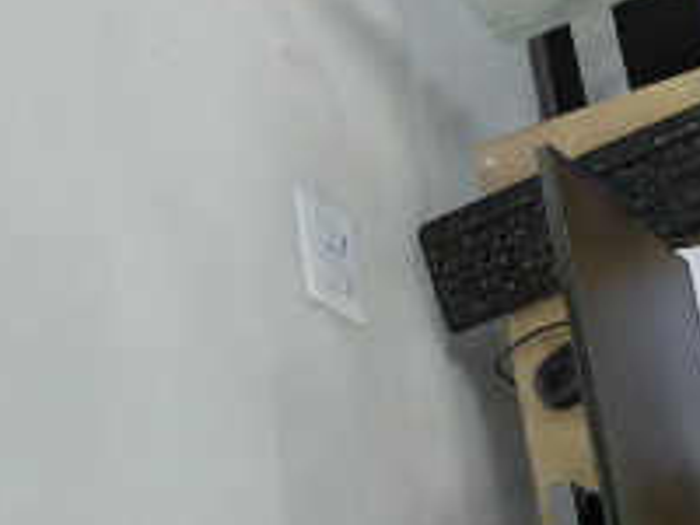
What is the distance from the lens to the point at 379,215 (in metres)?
1.548

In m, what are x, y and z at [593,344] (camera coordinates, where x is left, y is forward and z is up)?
(-0.176, 0.982, -0.059)

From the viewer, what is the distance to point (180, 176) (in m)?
1.161

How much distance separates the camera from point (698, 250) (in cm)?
147.5

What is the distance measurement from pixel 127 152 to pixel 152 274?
0.099 metres

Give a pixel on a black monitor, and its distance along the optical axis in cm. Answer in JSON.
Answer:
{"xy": [680, 495], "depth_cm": 106.4}

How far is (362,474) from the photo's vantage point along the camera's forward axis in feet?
4.337

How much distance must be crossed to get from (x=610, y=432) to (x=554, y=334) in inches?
22.99

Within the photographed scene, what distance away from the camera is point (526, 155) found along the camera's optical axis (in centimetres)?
162.0

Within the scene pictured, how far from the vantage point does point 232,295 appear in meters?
1.187

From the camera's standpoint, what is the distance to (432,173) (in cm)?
175.3

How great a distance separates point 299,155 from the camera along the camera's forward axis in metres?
1.392

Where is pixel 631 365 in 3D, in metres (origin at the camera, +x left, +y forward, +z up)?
(-0.218, 1.050, -0.080)
